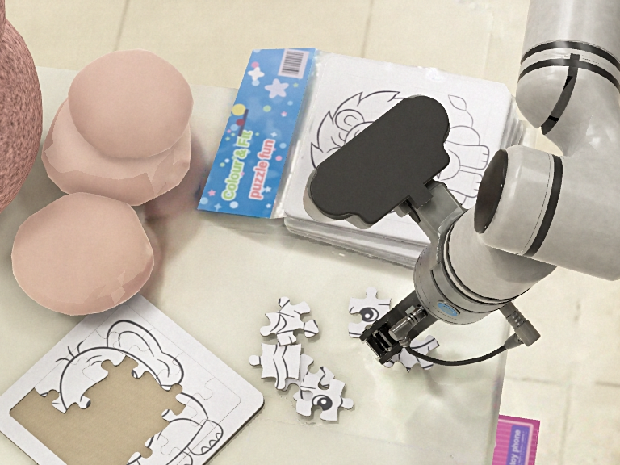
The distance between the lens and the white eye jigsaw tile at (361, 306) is 1.61 m.
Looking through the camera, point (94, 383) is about 1.59 m away.
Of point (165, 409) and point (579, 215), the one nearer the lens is point (579, 215).
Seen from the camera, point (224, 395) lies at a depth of 1.58 m.
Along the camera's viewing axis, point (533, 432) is 1.92 m out.
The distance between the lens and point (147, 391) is 1.59 m.
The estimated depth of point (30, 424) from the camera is 1.58 m.
